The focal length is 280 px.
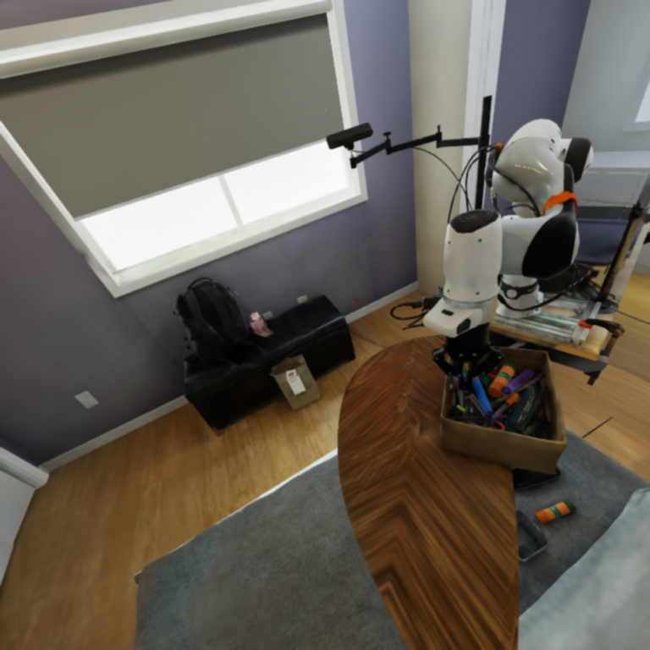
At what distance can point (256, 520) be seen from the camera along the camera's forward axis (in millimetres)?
1051

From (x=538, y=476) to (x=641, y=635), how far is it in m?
0.392

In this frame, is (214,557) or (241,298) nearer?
(214,557)

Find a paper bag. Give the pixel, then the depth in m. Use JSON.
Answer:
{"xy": [290, 369], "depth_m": 1.850}

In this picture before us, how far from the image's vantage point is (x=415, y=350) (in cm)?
87.4

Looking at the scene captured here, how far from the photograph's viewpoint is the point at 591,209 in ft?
4.988

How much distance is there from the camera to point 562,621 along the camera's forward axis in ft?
1.912

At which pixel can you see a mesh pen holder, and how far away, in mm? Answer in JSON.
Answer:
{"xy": [528, 542], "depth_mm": 824}

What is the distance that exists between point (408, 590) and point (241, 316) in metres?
1.803

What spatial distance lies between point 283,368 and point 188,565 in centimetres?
105.7

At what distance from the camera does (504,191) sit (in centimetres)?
60.3

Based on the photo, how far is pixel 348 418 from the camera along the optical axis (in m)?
0.740

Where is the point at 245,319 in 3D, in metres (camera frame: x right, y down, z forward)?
(-0.629, -0.044, 2.218)

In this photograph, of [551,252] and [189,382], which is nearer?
[551,252]

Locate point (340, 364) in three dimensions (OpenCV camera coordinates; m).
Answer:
(0.124, 0.311, 2.204)

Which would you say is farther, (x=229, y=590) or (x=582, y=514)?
(x=229, y=590)

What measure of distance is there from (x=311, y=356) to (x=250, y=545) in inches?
47.30

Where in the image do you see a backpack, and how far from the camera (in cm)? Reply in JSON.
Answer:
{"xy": [209, 312], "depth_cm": 185.3}

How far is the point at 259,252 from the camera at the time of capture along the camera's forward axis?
6.617 ft

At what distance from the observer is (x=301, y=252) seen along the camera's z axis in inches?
84.83
